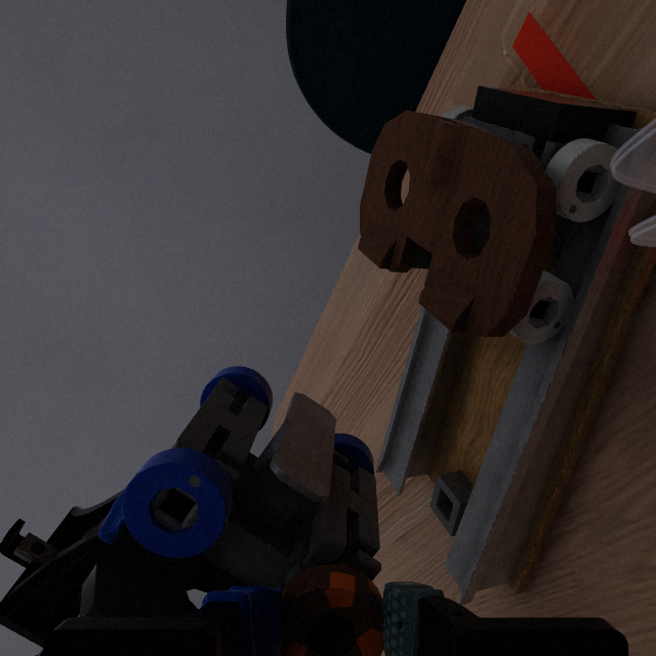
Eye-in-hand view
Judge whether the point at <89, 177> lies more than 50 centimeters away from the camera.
yes
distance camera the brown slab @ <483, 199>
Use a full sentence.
The camera is separated from the brown slab @ <483, 199> by 24.0 centimeters.
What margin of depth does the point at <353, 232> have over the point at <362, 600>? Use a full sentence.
Behind the point at <362, 600>, at a greater camera distance, sits the point at <353, 232>, by 112.3 centimeters.
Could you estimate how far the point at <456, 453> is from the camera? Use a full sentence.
In camera coordinates, the point at <456, 453> has a depth of 39.8 centimeters.
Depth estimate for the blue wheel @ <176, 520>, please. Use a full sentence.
The blue wheel @ <176, 520> has a depth from the camera of 18.3 centimeters.
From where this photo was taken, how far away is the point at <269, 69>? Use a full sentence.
The picture puts the point at <269, 69> at a depth of 113.0 centimeters.
